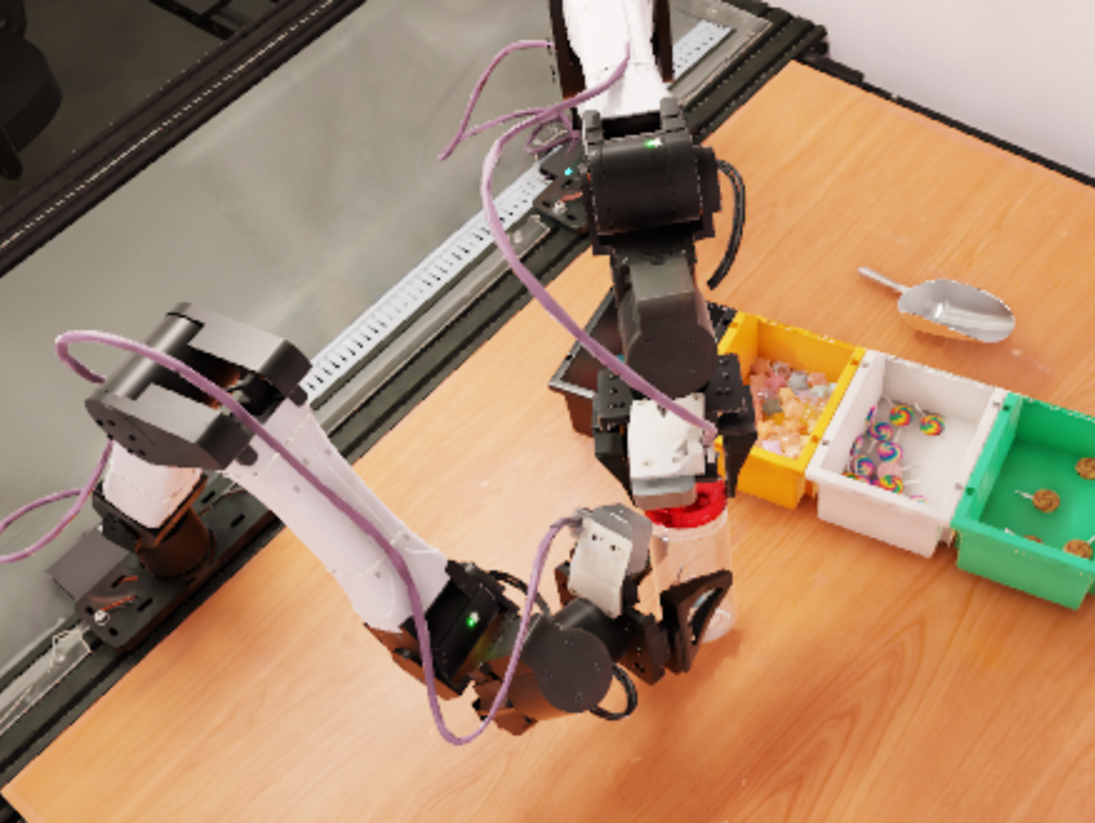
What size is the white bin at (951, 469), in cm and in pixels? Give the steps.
Actual span ≈ 12.0 cm
Opposite edges: (830, 422), (969, 476)
Apparent span = √((969 - 830)² + (476 - 422)²) = 149 px
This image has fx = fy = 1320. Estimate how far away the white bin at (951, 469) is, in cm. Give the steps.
Distance from the camera = focal length · actual span / apparent span = 1320 · 12.0 / 149 = 106.3 cm
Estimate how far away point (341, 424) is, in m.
1.276
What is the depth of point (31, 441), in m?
1.322
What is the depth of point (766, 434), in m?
1.178
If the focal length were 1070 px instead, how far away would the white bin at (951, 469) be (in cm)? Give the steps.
Distance from the camera = focal length · actual span / apparent span = 1070 · 12.0 / 149 = 86.2 cm
